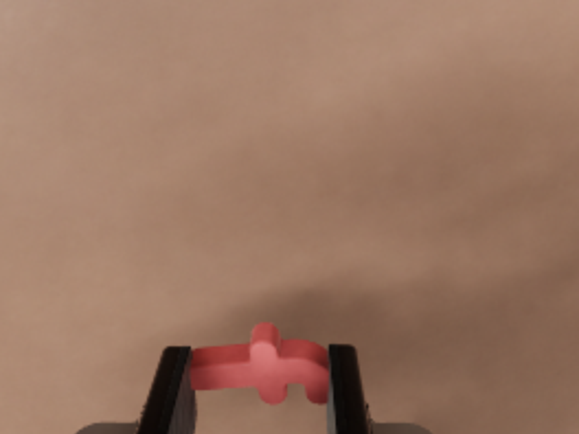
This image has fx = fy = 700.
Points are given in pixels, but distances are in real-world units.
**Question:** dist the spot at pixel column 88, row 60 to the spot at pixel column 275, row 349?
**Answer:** Around 9.1 cm, point to point.

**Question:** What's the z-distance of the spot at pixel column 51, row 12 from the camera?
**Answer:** I'd estimate 17.2 cm.

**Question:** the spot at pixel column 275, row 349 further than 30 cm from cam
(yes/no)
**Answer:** no

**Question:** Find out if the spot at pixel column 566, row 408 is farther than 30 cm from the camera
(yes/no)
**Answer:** no

